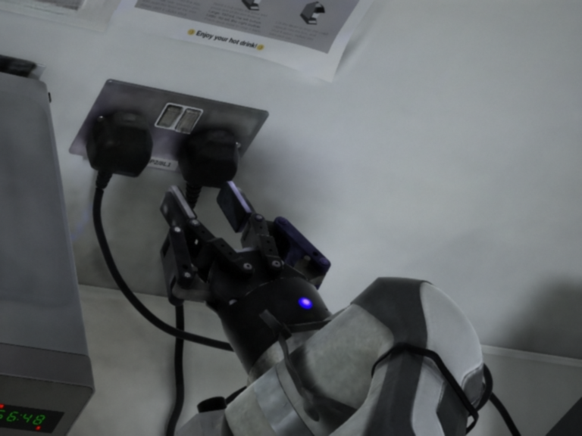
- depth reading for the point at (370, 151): 1.58 m
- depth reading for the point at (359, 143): 1.57 m
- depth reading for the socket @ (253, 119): 1.52 m
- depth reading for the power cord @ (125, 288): 1.58 m
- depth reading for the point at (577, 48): 1.54 m
